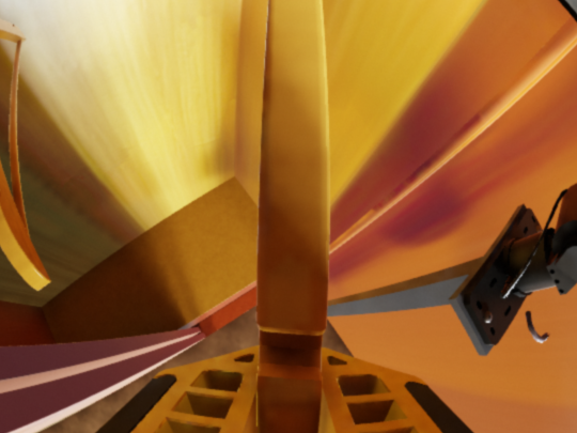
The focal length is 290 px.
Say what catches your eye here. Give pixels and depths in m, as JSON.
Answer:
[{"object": "yellow brown wooden hanger", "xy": [290, 175], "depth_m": 0.057}, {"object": "dark red striped panel", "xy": [29, 408], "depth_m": 0.122}]

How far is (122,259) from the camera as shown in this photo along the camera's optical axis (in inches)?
44.07

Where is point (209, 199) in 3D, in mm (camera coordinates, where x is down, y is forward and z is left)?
(-81, 1291, 362)

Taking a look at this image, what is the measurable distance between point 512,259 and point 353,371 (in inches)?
11.52

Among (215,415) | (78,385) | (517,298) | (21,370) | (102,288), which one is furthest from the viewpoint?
(102,288)

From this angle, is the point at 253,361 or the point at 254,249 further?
the point at 254,249

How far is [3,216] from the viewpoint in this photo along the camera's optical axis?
0.12 meters

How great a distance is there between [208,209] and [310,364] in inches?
50.09

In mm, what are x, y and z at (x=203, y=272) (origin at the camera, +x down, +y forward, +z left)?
(235, 1171, 363)

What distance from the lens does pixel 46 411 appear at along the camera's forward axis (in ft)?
0.46

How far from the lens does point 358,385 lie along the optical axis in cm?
6.4

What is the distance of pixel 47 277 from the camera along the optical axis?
0.15 meters

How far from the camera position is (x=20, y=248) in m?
0.13

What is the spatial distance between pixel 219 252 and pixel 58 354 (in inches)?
39.19

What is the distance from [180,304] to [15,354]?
100.6cm

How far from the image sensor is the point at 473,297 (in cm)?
23.5

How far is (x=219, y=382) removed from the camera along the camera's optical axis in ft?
0.22

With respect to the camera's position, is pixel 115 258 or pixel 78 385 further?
pixel 115 258
